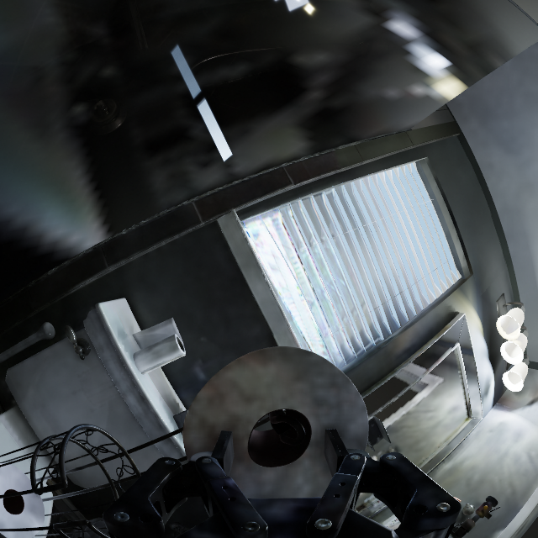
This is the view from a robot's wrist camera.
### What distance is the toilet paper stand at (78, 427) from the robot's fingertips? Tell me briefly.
Around 9.6 inches, I'd say.

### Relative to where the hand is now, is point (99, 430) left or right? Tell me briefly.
Left, that's it.

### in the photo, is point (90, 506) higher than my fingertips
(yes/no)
No.

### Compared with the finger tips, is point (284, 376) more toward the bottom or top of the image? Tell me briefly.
Point (284, 376) is closer to the top edge than the finger tips.

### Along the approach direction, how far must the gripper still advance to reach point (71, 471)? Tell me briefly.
Roughly 4.8 inches ahead of the tips.

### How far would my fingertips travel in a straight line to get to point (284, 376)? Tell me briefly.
1.8 inches, roughly.

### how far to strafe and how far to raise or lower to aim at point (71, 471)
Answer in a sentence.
Slide 12.3 inches to the left and 7.2 inches down.

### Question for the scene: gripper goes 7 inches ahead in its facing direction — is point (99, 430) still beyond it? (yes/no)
no

